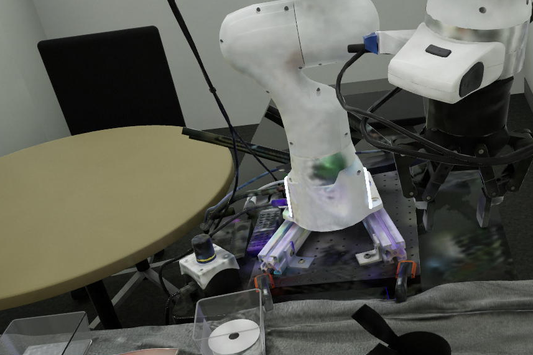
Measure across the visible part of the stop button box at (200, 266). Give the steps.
Actual size ≈ 10.4 cm
Edges: (180, 269), (236, 261)
Size in the image = √((236 − 180)² + (269 − 261)²) = 57 px
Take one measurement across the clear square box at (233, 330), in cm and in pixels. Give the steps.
Actual size ≈ 10.3 cm
Edges: (192, 339), (264, 325)
Size in the image = √((264 − 192)² + (339 − 325)²) = 73 px
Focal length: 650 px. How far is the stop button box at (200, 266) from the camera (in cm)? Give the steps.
Distance from the camera = focal length × actual size ÷ size in the image = 650 × 10.4 ÷ 57 = 118.6 cm
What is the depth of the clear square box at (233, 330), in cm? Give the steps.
Distance from the camera = focal length × actual size ÷ size in the image = 650 × 10.3 ÷ 73 = 91.7 cm
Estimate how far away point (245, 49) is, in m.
0.994
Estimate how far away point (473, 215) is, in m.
1.277
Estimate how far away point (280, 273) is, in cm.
115.4
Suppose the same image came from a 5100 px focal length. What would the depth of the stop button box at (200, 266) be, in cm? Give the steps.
Distance from the camera = focal length × actual size ÷ size in the image = 5100 × 10.4 ÷ 57 = 930.5 cm
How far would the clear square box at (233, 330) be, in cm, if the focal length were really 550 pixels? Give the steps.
Distance from the camera = focal length × actual size ÷ size in the image = 550 × 10.3 ÷ 73 = 77.6 cm
